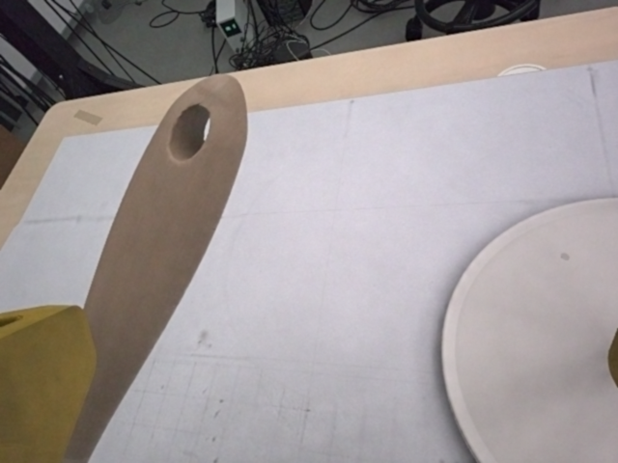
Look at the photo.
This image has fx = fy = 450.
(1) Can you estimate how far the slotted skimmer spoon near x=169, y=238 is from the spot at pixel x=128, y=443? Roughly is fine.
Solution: 12 inches
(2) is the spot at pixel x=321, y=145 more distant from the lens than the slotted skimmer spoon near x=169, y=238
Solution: yes
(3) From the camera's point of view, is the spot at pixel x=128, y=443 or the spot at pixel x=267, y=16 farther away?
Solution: the spot at pixel x=267, y=16
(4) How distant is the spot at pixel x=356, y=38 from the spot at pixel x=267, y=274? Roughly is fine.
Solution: 53 inches
